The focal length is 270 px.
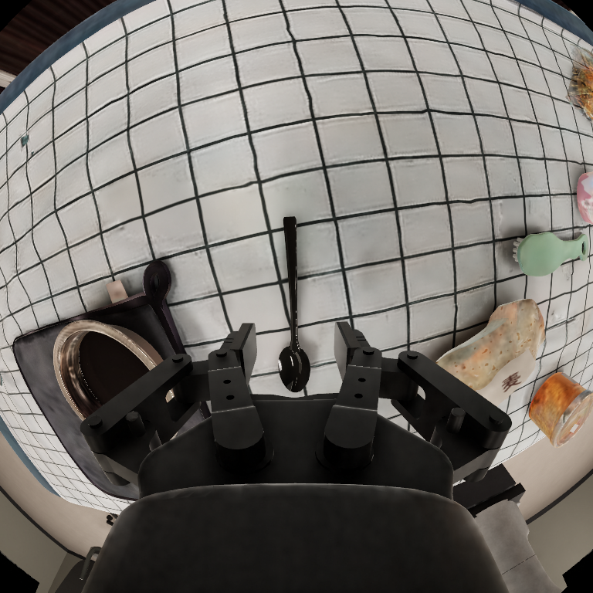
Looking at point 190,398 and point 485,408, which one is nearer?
point 485,408

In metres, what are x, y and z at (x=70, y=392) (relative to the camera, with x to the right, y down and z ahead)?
(-0.214, 0.091, 0.186)

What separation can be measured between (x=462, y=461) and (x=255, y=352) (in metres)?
0.120

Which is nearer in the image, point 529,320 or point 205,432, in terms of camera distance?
point 205,432

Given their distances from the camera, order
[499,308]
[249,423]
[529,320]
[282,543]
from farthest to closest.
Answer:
[499,308] > [529,320] > [249,423] > [282,543]

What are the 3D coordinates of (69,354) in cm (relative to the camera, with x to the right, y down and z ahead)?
(-20.6, 5.3, 18.5)

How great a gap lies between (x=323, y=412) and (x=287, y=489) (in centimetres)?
5.3

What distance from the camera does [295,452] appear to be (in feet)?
0.204

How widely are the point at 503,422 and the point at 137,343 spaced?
0.743 ft

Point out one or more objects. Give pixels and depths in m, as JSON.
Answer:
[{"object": "black spoon", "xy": [296, 357], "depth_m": 0.219}, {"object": "green brush", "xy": [537, 262], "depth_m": 0.178}]

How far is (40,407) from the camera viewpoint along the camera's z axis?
24.0 centimetres

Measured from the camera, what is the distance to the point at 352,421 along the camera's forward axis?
6.1cm

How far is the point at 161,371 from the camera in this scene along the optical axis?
97mm

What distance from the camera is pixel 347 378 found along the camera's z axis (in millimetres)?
85

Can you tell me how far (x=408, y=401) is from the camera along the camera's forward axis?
0.349ft

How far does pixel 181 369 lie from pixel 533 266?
27.4cm

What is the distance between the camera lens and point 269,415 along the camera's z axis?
77 millimetres

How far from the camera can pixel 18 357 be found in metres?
0.216
